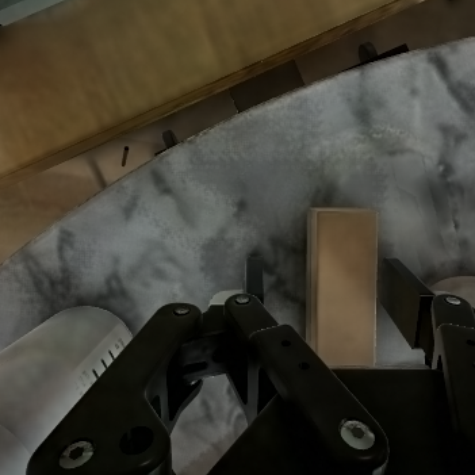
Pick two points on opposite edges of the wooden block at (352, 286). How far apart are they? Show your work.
True size ≈ 2.6 cm
Opposite edges: (311, 286), (376, 287)
Size in pixels = √((376 − 311)² + (287 − 286)²) = 65 px
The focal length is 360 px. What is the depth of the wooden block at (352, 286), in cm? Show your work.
Depth = focal length × true size / size in pixels = 360 × 2.6 / 65 = 14.4 cm
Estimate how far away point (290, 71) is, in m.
0.804
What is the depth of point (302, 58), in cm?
90.1
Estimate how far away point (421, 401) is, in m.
0.079
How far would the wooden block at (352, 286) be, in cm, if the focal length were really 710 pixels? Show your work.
Depth = focal length × true size / size in pixels = 710 × 2.6 / 65 = 28.4 cm
